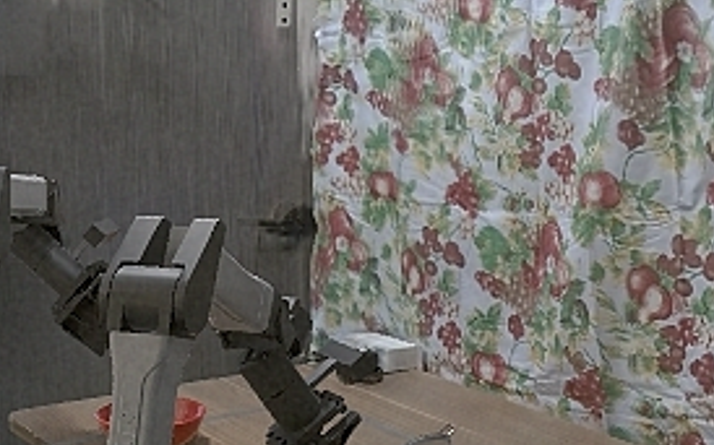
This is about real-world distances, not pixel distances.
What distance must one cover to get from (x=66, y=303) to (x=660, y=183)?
2.907ft

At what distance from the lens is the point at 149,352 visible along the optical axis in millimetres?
1233

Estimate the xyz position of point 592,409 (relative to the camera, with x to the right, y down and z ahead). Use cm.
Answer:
(36.8, 29.3, 205.1)

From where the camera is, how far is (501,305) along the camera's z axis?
2.23 m

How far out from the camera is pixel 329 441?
1.54m

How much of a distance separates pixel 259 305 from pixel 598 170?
2.404 feet

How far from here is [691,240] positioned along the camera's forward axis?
6.189 ft

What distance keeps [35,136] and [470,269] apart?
1.50 metres

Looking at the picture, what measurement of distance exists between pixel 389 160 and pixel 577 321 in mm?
577

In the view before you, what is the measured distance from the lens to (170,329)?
1232mm

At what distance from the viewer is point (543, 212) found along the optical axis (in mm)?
2136

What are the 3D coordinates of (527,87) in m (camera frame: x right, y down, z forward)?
(0.275, -0.218, 2.133)

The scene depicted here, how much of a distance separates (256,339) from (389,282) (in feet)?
3.34

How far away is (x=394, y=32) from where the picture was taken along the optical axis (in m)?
2.43

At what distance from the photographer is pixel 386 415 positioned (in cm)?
212.9

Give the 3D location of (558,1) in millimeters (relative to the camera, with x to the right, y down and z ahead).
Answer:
(312, -341, 2052)

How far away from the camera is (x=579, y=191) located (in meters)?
2.03
